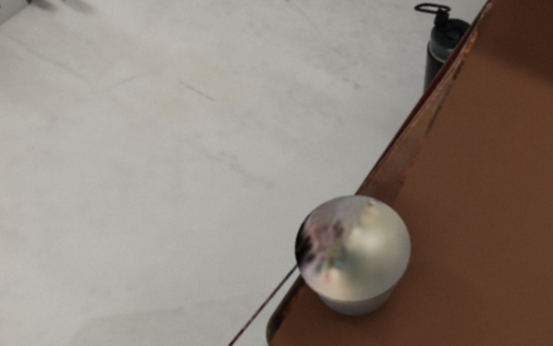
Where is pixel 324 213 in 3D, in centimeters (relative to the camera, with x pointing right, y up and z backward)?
(3.1, -2.5, -41.2)

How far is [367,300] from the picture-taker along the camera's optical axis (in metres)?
0.389

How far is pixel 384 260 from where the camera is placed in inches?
15.34

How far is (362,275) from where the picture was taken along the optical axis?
0.387 metres

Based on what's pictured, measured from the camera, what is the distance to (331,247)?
397mm

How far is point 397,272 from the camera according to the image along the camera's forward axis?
1.280 feet

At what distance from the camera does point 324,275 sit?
0.391m

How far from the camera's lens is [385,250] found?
0.393 metres

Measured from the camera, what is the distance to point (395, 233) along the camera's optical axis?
0.399 metres

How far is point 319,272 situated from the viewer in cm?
39.3
